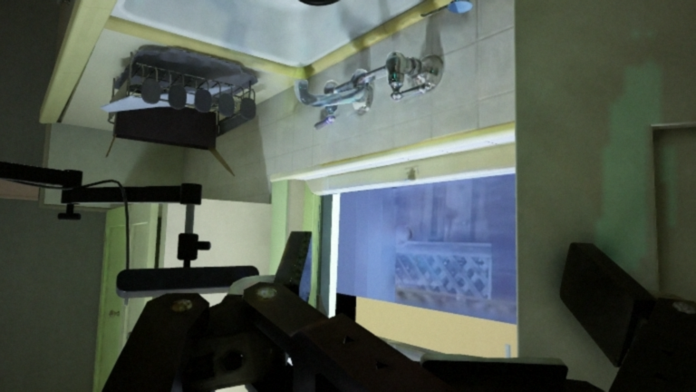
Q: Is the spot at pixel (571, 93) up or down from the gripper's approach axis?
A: up
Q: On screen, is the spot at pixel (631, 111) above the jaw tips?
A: yes
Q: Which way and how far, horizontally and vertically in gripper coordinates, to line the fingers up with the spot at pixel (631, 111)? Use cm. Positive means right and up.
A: 6.8, 4.9
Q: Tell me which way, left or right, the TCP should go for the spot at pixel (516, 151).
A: right
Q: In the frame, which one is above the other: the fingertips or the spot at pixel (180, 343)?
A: the fingertips
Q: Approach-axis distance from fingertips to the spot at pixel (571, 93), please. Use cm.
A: 1.7
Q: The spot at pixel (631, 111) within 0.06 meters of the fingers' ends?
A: no
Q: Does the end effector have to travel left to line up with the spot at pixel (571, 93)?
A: no
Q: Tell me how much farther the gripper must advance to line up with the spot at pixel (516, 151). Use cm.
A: 1.6
